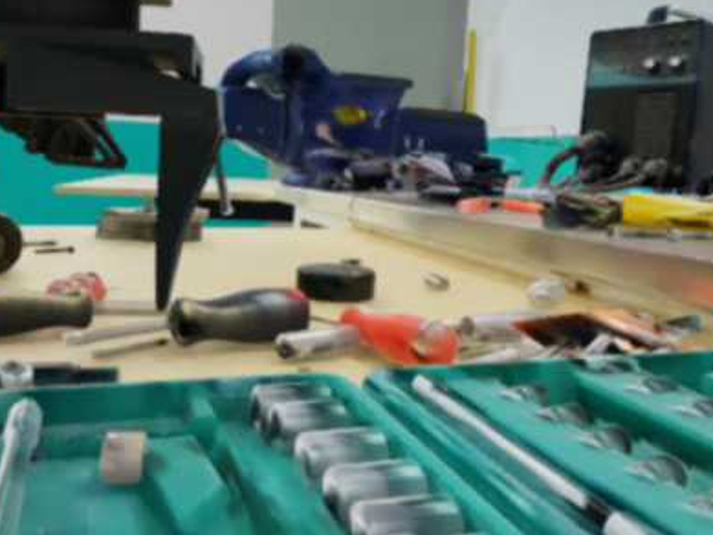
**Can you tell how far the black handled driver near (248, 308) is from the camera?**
14.5 inches.

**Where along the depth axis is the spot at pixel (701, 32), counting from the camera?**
49.7 inches.

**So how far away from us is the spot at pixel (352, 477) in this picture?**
7.0 inches.

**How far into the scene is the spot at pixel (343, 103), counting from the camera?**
51.3 inches.

